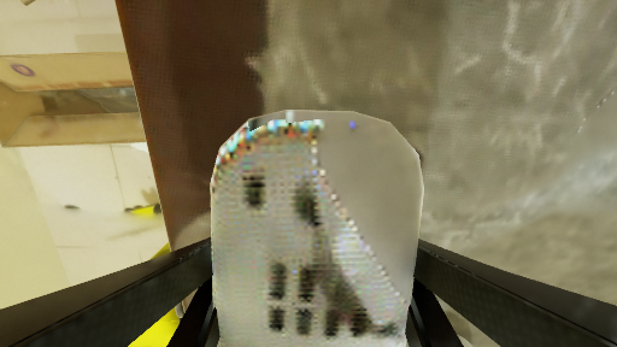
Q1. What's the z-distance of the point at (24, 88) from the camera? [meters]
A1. Approximately 0.461 meters.

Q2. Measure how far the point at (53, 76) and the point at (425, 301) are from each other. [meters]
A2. About 0.720 meters apart.

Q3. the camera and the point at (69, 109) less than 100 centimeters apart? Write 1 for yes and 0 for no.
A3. 1

